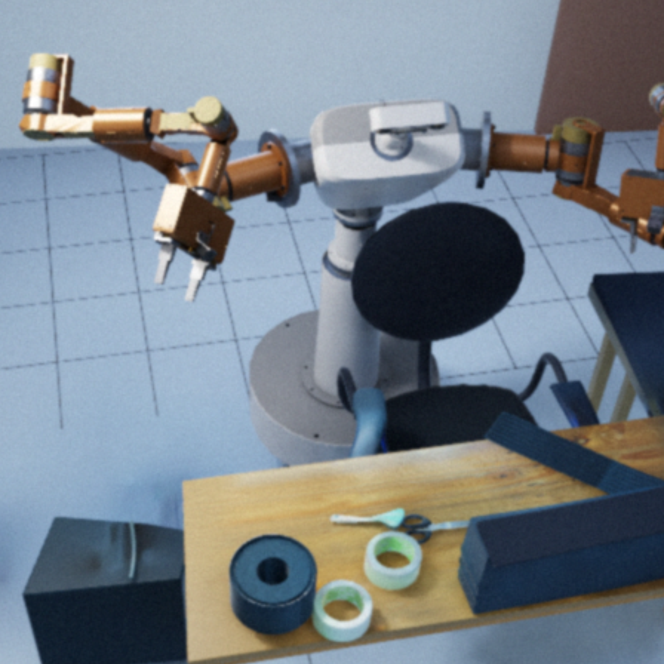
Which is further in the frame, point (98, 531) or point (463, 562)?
point (98, 531)

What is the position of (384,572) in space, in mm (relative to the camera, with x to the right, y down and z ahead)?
(99, 451, 2070)

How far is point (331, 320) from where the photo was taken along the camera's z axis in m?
2.881

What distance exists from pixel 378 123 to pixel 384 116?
0.058 feet

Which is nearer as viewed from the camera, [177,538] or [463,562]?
[463,562]

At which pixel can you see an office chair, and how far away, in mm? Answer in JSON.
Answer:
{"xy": [421, 263], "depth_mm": 2623}

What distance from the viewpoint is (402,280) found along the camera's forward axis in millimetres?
2657

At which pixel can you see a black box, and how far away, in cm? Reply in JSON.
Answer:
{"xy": [104, 586], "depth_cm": 256.2}

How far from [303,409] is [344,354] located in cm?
20.4

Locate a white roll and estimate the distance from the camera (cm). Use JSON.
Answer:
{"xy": [360, 624], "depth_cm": 198.9}

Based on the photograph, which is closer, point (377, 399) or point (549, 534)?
point (549, 534)

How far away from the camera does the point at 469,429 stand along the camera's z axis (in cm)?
274.9

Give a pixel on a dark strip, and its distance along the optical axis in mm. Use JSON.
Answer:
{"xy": [555, 458], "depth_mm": 2342}

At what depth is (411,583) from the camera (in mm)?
2106

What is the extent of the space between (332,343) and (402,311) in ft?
0.891

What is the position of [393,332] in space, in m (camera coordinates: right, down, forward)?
(0.155, 0.002, 2.797)

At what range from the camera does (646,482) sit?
7.555 ft

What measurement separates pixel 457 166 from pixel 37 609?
1.404 m

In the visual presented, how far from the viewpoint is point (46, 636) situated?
266.4cm

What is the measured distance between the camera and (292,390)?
10.067ft

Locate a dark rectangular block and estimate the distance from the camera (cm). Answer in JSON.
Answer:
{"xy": [638, 515], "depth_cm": 201.3}

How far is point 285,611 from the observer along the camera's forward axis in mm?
1965
